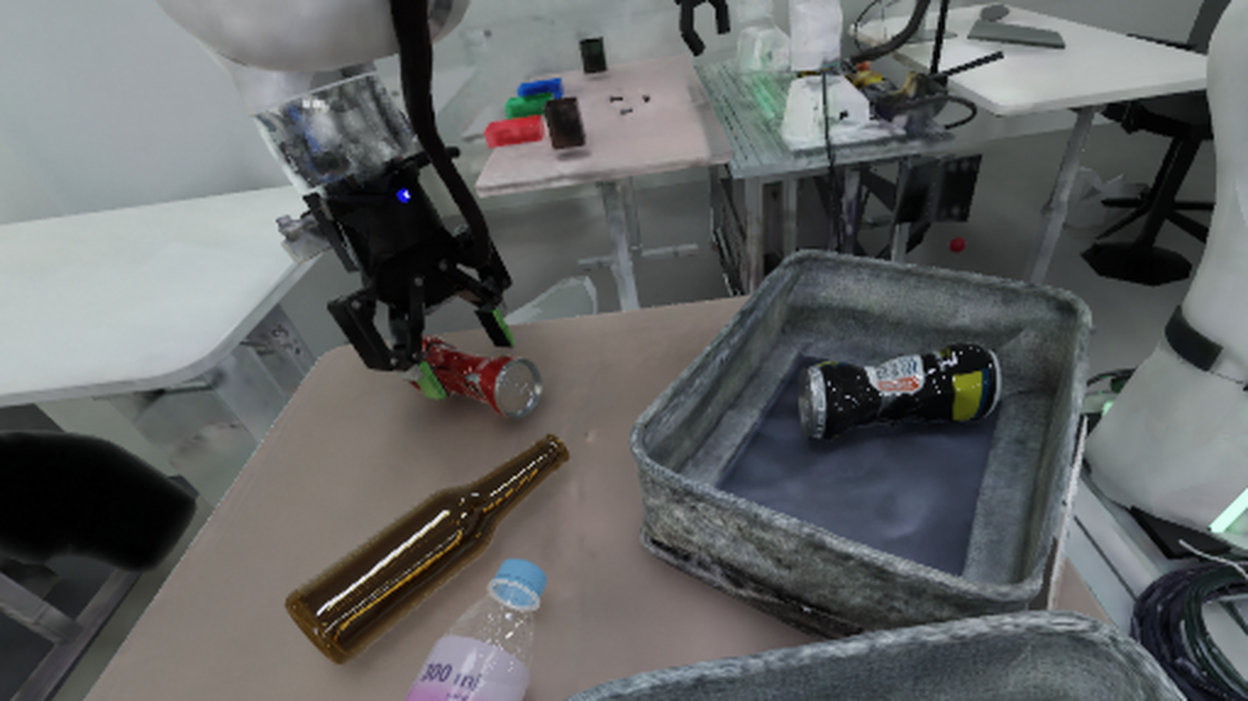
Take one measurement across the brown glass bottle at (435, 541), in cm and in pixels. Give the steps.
Physical span ≈ 5.0 cm
Endpoints: (410, 508), (458, 572)
Span in the image = √((458 − 410)² + (572 − 508)²) = 80 px
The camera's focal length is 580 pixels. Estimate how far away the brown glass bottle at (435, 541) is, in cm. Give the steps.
Depth = focal length × physical span ÷ span in the image = 580 × 5.0 ÷ 80 = 36.2 cm
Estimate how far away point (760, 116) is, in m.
1.59
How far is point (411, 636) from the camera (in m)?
0.36
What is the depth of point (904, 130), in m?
1.37
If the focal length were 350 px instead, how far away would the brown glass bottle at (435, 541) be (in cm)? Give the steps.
Depth = focal length × physical span ÷ span in the image = 350 × 5.0 ÷ 80 = 21.9 cm
